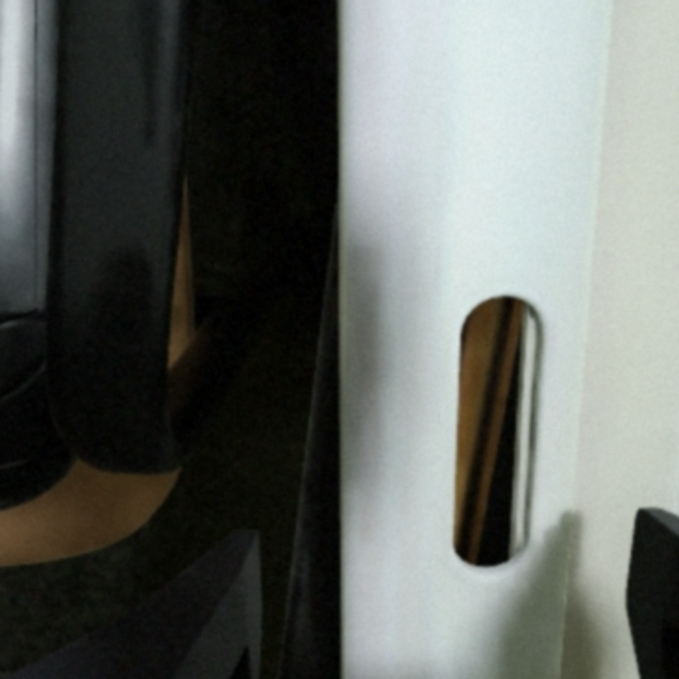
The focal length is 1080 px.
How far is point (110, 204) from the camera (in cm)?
24.1
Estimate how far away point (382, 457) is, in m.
0.142
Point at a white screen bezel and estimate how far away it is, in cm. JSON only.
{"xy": [504, 135], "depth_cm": 13.1}
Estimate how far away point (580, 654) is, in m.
0.162
